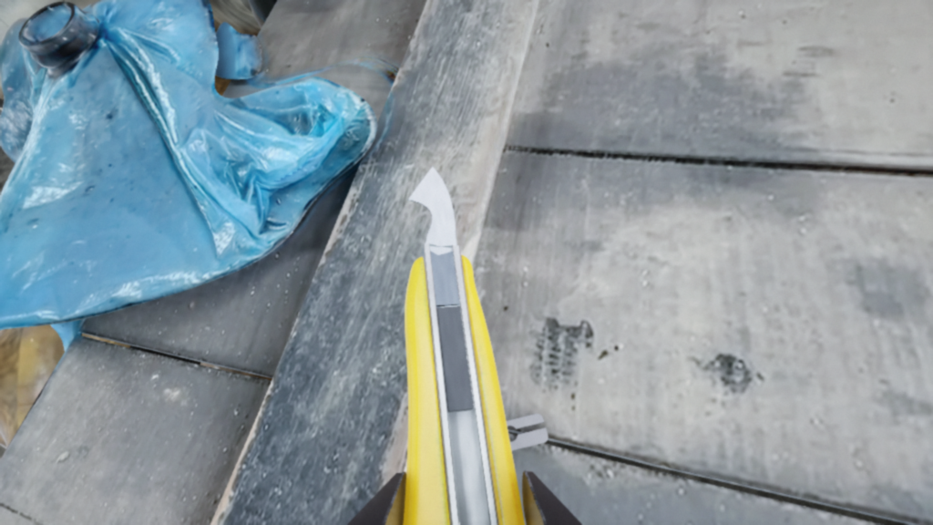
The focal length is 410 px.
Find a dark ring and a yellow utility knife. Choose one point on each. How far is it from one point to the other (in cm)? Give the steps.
Dark ring: at (70, 33), depth: about 25.7 cm
Yellow utility knife: at (444, 413), depth: about 8.5 cm
Difference across the image: about 30.0 cm
Depth difference = 25.7 - 8.5 = 17.2 cm
Straight-line distance = sqrt(difference across the image^2 + depth difference^2) = sqrt(30.0^2 + 17.2^2) = 34.6 cm
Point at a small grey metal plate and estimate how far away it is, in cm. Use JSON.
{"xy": [541, 438], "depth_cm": 16.2}
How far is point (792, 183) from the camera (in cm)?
18.9
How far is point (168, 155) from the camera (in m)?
0.237
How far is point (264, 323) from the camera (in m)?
0.209
